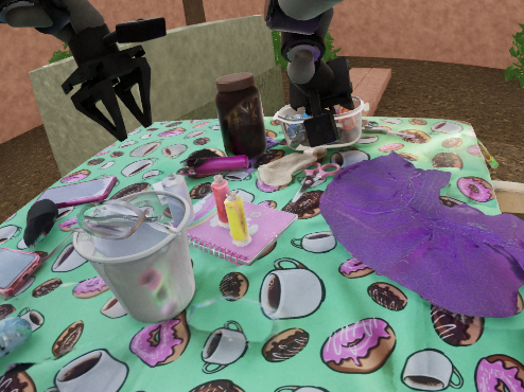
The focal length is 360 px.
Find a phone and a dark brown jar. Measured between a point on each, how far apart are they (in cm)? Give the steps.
Phone: at (10, 268), depth ≈ 40.9 cm
Dark brown jar: at (239, 130), depth ≈ 59.2 cm
Difference in the image plane ≈ 37.3 cm
Depth difference = 59.2 − 40.9 = 18.3 cm
Total distance = √(difference in the image plane² + depth difference²) = √(37.3² + 18.3²) = 41.5 cm
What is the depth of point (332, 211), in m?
0.450
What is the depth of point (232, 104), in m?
0.569
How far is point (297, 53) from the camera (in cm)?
42.7
